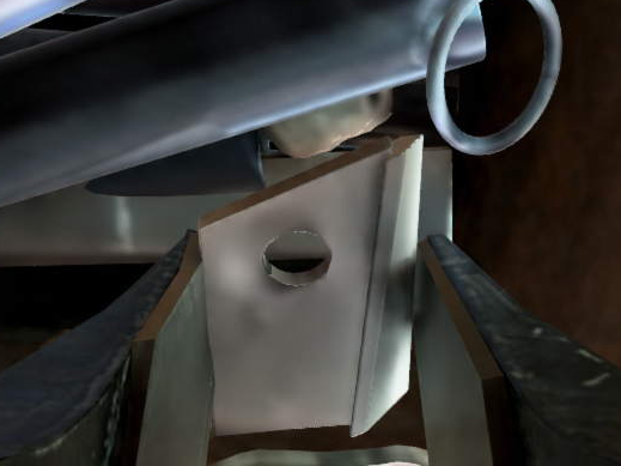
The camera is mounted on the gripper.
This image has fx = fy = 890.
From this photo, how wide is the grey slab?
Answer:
I'd say 32 millimetres.
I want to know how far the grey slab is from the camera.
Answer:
That's 140 millimetres.
